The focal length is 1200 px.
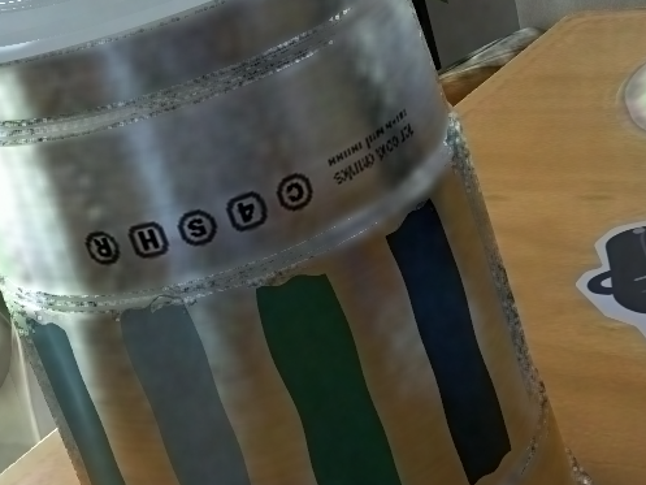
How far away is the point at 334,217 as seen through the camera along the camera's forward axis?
155 millimetres

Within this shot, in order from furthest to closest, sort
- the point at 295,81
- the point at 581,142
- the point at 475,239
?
1. the point at 581,142
2. the point at 475,239
3. the point at 295,81

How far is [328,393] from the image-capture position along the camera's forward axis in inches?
6.30

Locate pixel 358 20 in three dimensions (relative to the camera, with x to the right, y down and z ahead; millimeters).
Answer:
(5, -28, 155)

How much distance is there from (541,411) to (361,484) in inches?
1.62

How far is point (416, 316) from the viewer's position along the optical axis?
164 millimetres

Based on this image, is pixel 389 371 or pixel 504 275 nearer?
pixel 389 371

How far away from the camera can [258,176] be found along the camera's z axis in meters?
0.15

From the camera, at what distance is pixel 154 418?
0.16 m

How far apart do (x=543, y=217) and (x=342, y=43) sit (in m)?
0.20

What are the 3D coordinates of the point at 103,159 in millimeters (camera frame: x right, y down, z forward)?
(-27, -10, 149)

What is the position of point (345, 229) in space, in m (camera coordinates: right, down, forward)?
(0.003, -0.002, 0.156)

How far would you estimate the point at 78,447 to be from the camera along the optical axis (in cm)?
17.8

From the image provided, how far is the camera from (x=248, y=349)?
15.6cm

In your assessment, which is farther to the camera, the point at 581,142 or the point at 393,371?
the point at 581,142

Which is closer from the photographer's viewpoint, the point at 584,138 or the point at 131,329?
the point at 131,329

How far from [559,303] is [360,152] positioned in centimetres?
15.7

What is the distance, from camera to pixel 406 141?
0.531ft

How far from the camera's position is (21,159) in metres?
0.15

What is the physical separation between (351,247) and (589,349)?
0.14m

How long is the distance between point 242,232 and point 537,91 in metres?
0.30

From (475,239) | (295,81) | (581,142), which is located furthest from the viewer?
(581,142)
